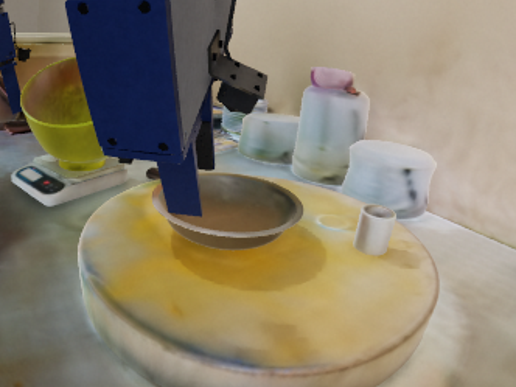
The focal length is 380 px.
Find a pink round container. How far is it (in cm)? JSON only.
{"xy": [344, 83], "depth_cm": 77.3}
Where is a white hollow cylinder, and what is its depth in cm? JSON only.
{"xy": [370, 223], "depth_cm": 41.1}
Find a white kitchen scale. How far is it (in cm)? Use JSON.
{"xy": [39, 177], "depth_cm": 57.9}
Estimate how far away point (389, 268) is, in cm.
39.3
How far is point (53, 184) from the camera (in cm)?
56.3
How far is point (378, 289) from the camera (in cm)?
35.1
